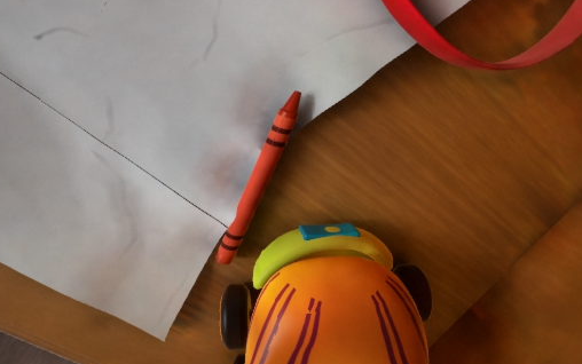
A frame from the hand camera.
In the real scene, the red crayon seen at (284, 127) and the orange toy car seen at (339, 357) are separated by 88mm, point to point.
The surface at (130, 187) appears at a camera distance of 151mm.
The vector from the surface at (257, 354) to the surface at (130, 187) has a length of 85mm.
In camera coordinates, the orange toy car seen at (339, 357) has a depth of 123mm.
